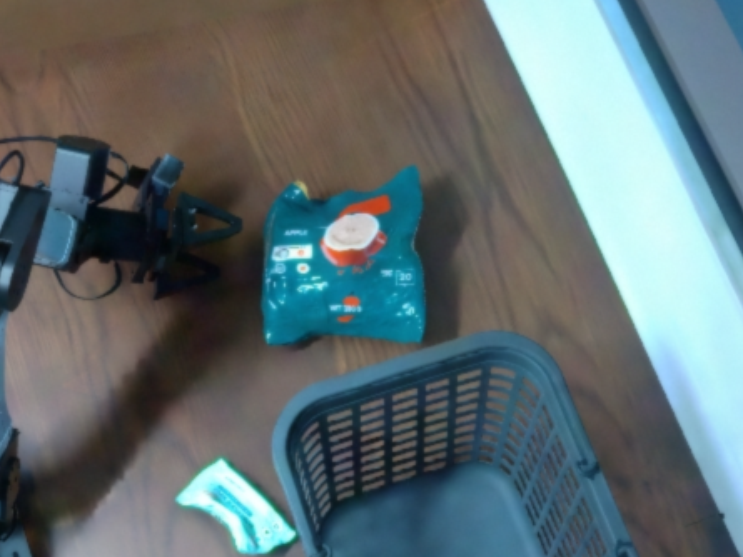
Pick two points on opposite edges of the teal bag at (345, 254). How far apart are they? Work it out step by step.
Actual size ≈ 17.2 cm
Edges: (265, 256), (417, 254)
Apparent size = √((417 − 265)² + (256 − 254)²) = 152 px
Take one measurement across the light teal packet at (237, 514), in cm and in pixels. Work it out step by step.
Actual size ≈ 11.7 cm
Edges: (196, 476), (272, 546)
Apparent size = √((272 − 196)² + (546 − 476)²) = 103 px
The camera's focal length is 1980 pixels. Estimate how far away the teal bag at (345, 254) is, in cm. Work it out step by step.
Depth = focal length × actual size / apparent size = 1980 × 17.2 / 152 = 224.1 cm
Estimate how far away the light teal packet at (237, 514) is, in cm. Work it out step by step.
Depth = focal length × actual size / apparent size = 1980 × 11.7 / 103 = 224.9 cm
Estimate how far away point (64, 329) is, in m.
2.265
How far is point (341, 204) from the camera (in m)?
2.308
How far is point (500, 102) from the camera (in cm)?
246.9
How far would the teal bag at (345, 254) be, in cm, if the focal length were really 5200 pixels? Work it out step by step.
Depth = focal length × actual size / apparent size = 5200 × 17.2 / 152 = 588.4 cm
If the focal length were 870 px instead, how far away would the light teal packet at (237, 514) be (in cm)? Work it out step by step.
Depth = focal length × actual size / apparent size = 870 × 11.7 / 103 = 98.8 cm
